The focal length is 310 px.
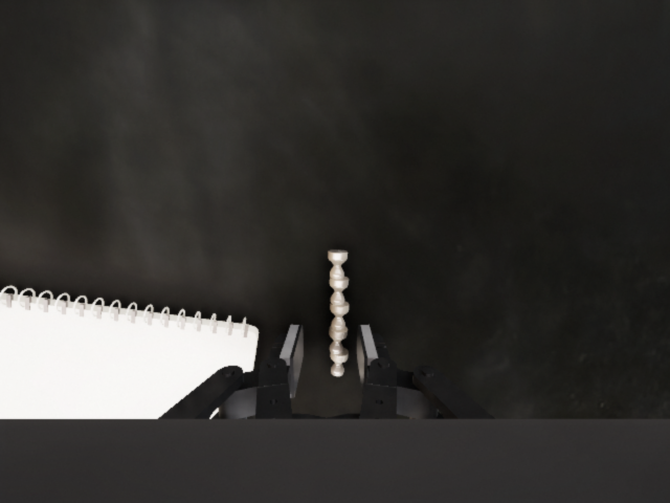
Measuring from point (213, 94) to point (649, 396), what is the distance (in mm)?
350

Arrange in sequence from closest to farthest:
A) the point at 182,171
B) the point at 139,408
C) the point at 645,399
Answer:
the point at 182,171
the point at 139,408
the point at 645,399

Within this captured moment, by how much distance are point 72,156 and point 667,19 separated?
315mm

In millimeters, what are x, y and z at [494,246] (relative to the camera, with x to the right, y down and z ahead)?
(96, -3, 186)

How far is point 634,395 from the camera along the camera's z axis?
0.735ft

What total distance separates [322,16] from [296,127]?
0.052 metres

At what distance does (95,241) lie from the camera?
16.3 centimetres

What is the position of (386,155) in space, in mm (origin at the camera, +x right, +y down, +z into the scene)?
(28, -52, 167)

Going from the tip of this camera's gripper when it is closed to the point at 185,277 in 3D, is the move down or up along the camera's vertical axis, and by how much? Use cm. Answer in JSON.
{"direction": "up", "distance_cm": 4.0}

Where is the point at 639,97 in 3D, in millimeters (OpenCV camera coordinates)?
(170, -86, 173)

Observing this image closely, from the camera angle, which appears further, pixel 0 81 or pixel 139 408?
pixel 139 408

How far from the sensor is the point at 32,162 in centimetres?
15.1

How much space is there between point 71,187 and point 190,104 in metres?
0.073

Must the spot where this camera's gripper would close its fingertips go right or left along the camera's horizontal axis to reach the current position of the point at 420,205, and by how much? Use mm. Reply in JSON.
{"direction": "right", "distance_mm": 51}

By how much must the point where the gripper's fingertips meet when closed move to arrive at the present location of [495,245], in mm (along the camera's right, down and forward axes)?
(99, -57, 6)

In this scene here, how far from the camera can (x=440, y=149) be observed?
0.554 feet

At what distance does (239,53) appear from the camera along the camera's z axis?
149mm

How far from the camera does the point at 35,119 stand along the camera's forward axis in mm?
147

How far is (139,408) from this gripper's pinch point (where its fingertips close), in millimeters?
116

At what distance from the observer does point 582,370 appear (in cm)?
21.4

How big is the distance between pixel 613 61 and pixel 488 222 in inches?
4.15

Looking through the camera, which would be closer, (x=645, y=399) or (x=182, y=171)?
(x=182, y=171)

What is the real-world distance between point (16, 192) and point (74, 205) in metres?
0.027

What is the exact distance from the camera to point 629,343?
212mm

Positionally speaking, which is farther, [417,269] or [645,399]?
[645,399]

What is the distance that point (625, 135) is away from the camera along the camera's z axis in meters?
0.177

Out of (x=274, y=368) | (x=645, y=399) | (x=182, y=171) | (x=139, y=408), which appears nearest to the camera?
(x=274, y=368)
